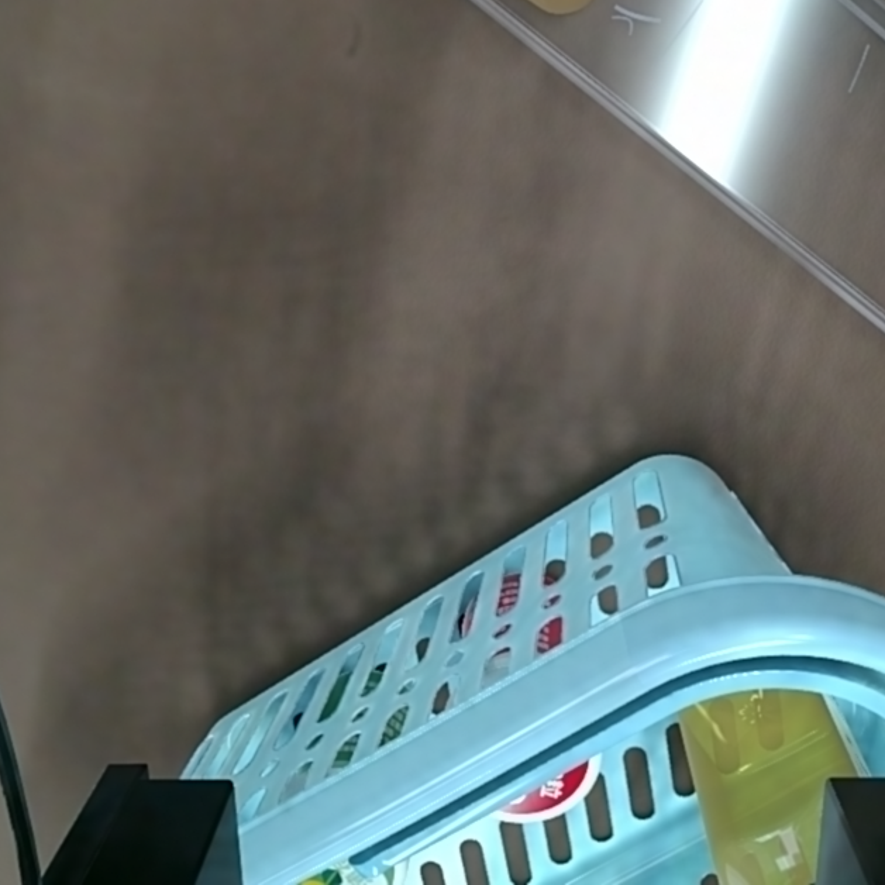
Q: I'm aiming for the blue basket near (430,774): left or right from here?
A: left
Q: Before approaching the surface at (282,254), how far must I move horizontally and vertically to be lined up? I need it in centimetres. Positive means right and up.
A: -9.1, 1.9
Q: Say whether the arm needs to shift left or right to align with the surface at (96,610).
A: left
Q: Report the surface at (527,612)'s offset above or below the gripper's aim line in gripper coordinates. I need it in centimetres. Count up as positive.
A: -8.3
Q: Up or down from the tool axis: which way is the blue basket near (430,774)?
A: down
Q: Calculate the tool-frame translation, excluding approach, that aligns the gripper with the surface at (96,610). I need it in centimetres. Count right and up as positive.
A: -18.0, -13.4
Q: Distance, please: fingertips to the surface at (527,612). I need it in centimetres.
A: 19.5
